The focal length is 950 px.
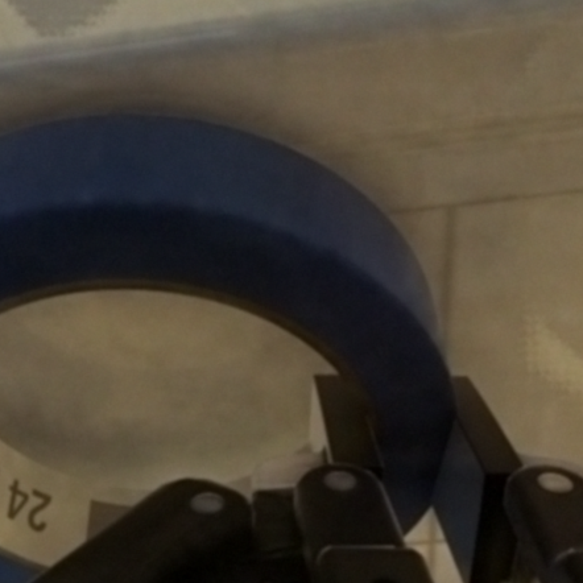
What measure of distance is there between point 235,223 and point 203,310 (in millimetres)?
66

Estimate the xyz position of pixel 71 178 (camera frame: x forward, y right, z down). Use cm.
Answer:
(13.0, -3.0, -1.5)

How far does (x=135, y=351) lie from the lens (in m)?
0.20

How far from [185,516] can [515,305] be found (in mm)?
101

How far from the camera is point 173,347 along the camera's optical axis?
0.20m

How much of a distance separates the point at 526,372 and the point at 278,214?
0.10 m

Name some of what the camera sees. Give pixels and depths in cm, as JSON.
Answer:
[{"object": "blue tape", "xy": [215, 206], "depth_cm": 12.8}]

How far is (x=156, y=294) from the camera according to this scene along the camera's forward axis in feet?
0.62

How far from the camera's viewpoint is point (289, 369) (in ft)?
0.68

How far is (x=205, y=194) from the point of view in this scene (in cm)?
13.0

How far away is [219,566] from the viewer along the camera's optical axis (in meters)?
0.12

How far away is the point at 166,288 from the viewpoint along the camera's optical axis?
0.14 meters

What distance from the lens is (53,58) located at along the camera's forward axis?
0.504ft

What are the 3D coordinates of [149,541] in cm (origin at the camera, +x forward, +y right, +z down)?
(11.3, -1.7, 3.0)
